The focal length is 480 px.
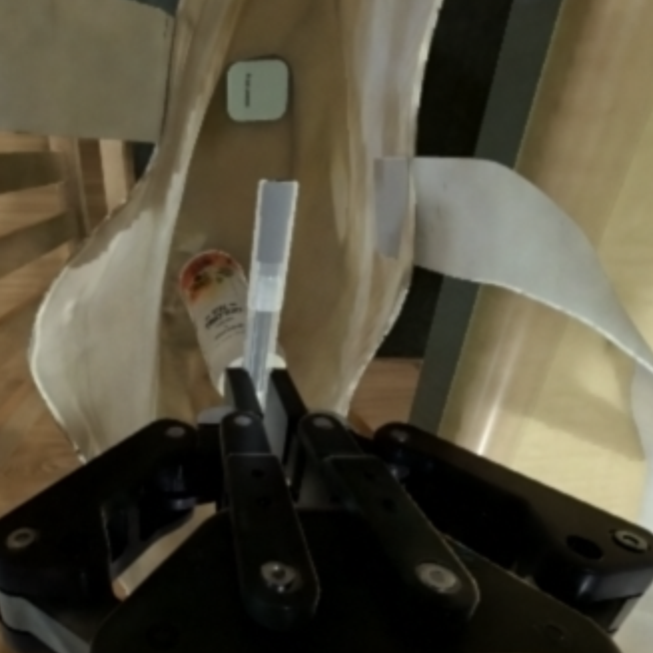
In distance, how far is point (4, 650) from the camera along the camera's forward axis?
170mm

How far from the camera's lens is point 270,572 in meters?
0.068

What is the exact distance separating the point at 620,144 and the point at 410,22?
0.114 metres

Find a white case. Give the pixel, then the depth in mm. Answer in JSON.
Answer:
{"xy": [258, 88], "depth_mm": 469}

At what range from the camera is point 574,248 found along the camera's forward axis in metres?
0.173

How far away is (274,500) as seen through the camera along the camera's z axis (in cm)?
8.5

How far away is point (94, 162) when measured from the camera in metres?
0.836

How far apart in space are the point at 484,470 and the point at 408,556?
4.5cm

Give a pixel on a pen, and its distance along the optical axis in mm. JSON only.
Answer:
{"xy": [262, 348], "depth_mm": 156}

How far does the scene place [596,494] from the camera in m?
0.317

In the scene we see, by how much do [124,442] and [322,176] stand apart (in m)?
0.384

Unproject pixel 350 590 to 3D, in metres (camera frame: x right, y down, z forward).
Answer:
(0.002, 0.046, 0.077)

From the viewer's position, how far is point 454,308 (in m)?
0.348

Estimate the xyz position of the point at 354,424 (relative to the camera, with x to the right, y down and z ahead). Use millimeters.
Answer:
(25, 243, 1065)

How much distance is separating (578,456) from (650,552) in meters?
0.214

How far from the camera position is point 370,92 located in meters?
0.208
